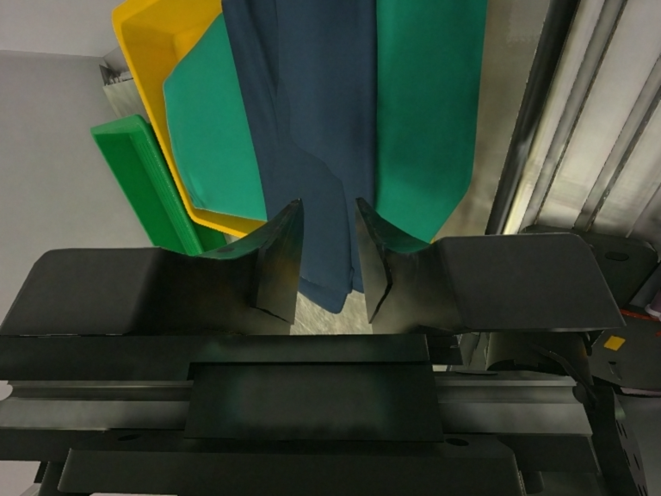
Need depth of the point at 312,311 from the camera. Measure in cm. 43.7 cm
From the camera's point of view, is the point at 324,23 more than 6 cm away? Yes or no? yes
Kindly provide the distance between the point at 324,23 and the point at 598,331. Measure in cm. 28.9 cm
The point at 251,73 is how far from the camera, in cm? 18.8 cm
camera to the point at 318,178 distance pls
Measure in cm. 19.6 cm
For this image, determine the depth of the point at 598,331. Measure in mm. 185 mm
